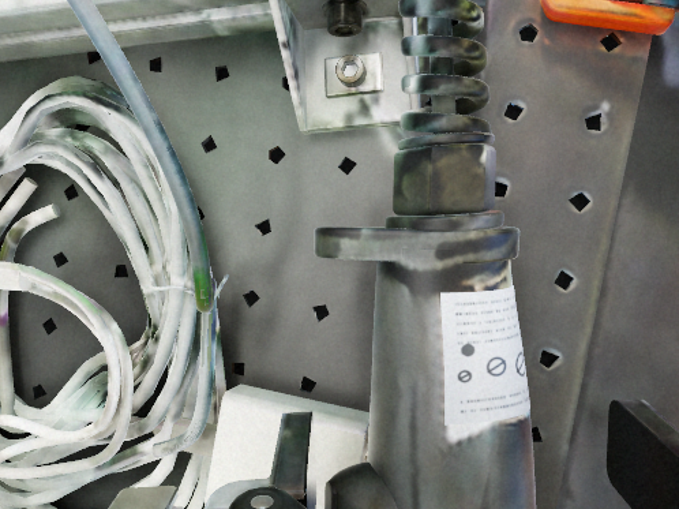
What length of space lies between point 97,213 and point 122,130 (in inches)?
1.45

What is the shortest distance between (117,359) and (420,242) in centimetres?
10.6

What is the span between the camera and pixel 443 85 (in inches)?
6.18

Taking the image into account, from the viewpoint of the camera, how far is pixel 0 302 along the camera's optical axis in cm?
23.5

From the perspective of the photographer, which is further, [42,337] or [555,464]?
[42,337]

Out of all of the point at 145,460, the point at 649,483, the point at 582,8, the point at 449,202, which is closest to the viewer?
the point at 649,483

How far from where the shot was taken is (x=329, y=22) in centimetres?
19.5

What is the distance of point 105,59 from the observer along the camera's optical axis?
0.149 m

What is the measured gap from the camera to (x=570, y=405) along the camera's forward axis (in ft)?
0.669

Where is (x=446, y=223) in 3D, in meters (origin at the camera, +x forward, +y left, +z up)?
(0.156, -0.026, 0.007)

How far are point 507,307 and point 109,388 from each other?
0.124m

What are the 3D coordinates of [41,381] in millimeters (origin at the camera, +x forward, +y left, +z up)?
(239, 112, -48)

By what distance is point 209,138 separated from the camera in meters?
0.231

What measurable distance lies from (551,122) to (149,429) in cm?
16.5

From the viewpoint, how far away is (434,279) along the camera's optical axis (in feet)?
0.518

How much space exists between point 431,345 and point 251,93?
0.383 ft

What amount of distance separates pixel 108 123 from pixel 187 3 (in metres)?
0.050

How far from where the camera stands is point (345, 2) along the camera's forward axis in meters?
0.192

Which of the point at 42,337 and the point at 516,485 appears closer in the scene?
the point at 516,485

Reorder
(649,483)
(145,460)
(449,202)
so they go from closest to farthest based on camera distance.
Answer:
(649,483), (449,202), (145,460)

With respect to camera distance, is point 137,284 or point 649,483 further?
point 137,284

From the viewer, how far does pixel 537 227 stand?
0.207m

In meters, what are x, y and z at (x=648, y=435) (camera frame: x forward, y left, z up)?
(0.135, -0.065, -0.038)
